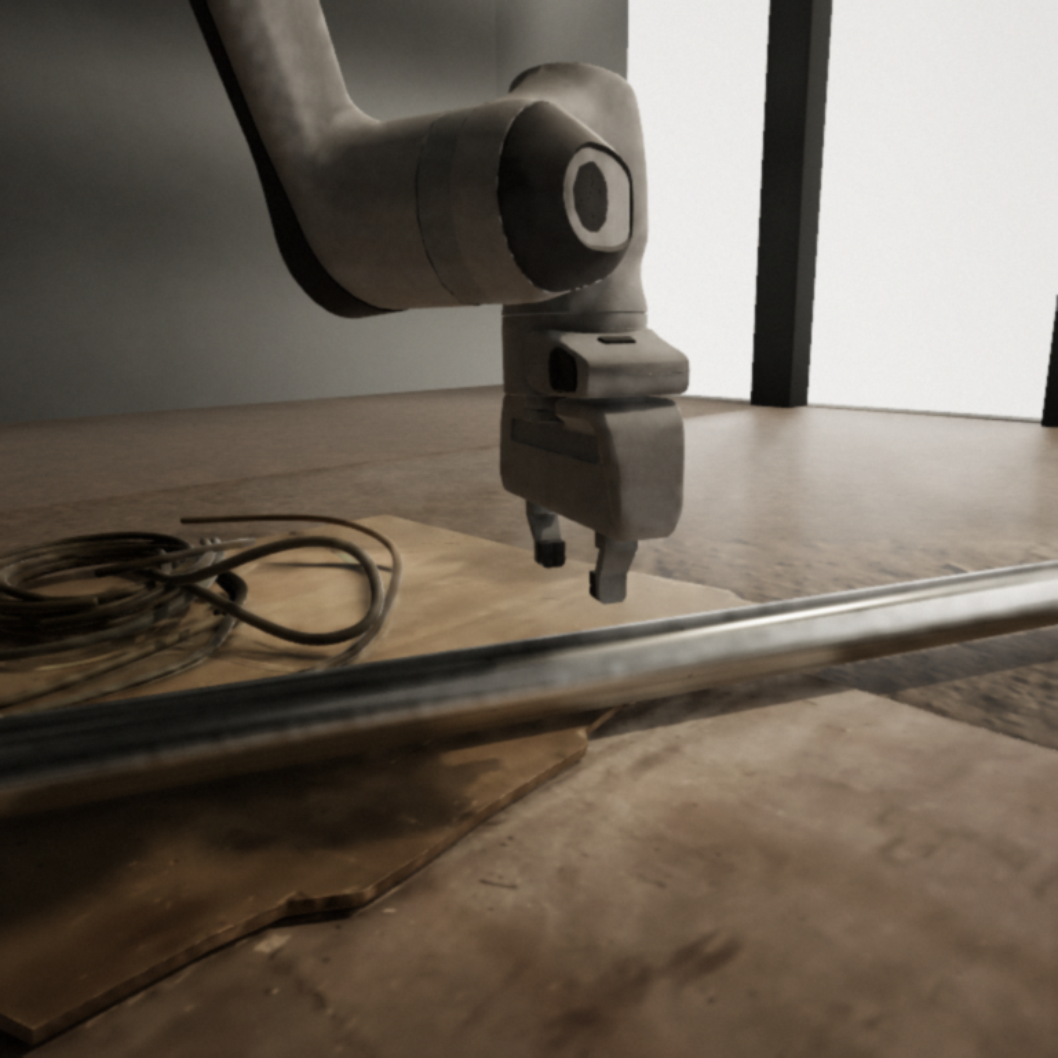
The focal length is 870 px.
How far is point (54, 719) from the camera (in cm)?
46.9
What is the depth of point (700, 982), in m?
0.361
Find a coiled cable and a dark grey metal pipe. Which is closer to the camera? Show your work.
Coiled cable: at (35, 609), depth: about 72.3 cm
Dark grey metal pipe: at (161, 726), depth: about 47.7 cm
Depths: 47.7 < 72.3
Closer to the camera: dark grey metal pipe
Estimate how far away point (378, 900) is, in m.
0.414
